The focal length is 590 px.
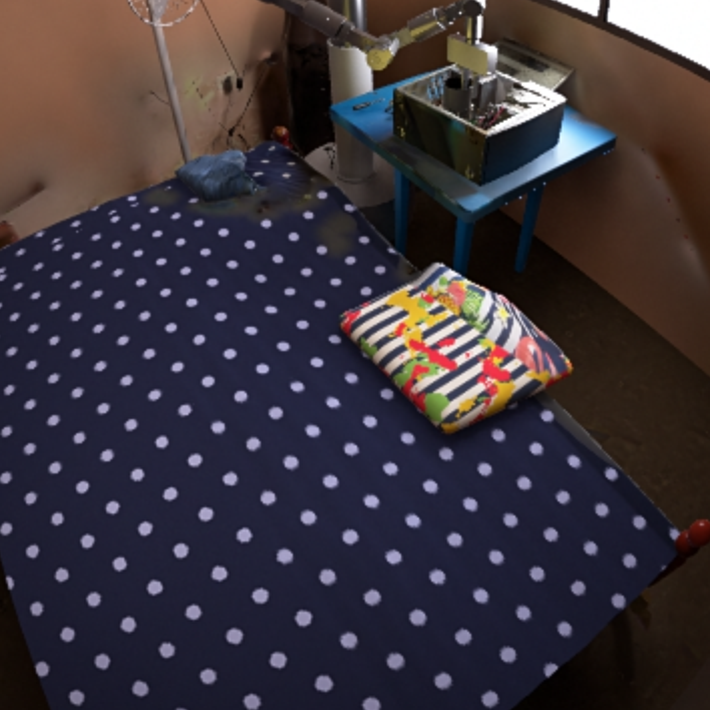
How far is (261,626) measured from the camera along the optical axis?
109.4 centimetres

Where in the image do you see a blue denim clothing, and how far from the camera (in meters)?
(227, 169), 1.908 meters

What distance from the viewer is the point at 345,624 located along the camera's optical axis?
1099 mm

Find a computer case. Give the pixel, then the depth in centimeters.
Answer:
(416, 111), 167.1 centimeters

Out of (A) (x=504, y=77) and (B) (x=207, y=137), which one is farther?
(B) (x=207, y=137)

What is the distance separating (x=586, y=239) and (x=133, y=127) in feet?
6.95

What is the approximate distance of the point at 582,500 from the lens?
1.31 metres

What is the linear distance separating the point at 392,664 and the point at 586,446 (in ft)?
2.32

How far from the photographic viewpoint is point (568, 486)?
1.33 m

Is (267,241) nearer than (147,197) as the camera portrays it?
Yes

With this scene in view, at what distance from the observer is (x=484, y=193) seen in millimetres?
1628

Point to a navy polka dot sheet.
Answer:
(291,494)

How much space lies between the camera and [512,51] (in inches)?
77.83

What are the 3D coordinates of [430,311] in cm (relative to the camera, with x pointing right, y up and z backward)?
(20.4, 11.5, -159.2)

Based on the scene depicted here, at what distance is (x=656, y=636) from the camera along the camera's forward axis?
148.9 cm

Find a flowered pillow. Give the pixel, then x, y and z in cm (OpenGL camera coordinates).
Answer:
(484, 368), at (32.8, -3.7, -147.5)

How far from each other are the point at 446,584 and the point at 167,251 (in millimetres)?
1271

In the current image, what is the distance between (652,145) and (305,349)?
1.35 m

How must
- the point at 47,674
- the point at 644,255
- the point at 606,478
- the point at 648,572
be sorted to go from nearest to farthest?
the point at 47,674 < the point at 648,572 < the point at 606,478 < the point at 644,255

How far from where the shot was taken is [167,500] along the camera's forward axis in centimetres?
126.4

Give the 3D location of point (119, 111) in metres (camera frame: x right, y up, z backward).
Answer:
(-1.090, 1.114, -2.407)
